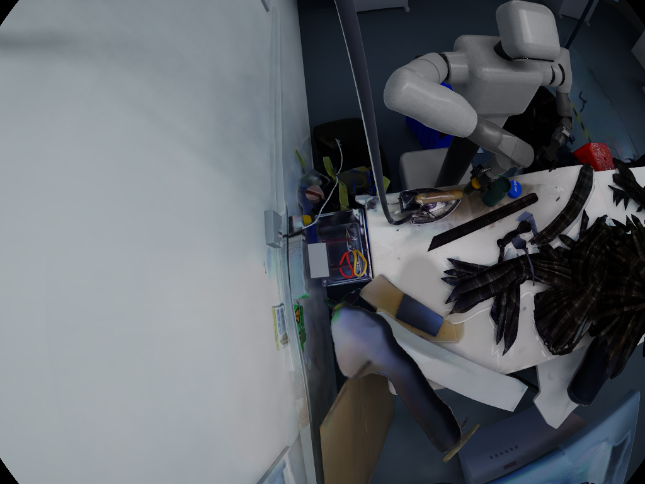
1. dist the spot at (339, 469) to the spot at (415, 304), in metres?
0.673
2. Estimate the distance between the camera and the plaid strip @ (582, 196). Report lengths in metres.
0.789
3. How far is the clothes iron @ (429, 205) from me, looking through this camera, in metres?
0.955
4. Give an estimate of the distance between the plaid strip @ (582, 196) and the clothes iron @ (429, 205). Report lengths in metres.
0.788
